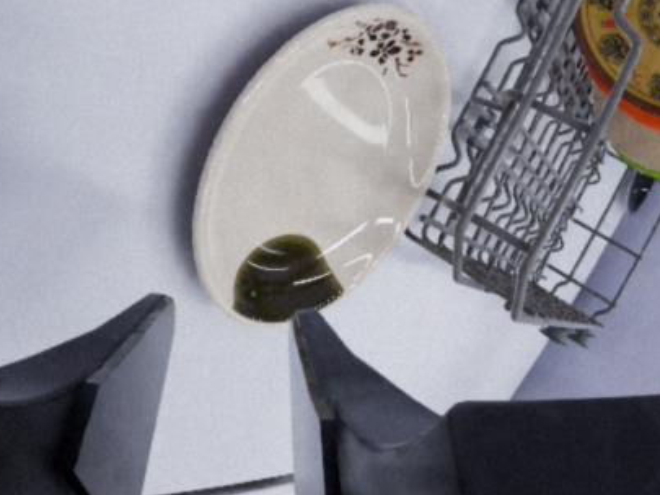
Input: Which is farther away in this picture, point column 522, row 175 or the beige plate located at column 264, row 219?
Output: point column 522, row 175
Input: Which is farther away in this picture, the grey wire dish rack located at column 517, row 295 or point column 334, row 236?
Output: point column 334, row 236
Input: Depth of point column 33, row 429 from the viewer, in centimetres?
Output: 6.4 centimetres
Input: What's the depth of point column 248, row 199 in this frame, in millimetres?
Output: 246 millimetres
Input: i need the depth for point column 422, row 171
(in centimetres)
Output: 31.5 centimetres
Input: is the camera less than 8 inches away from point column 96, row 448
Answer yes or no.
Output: yes
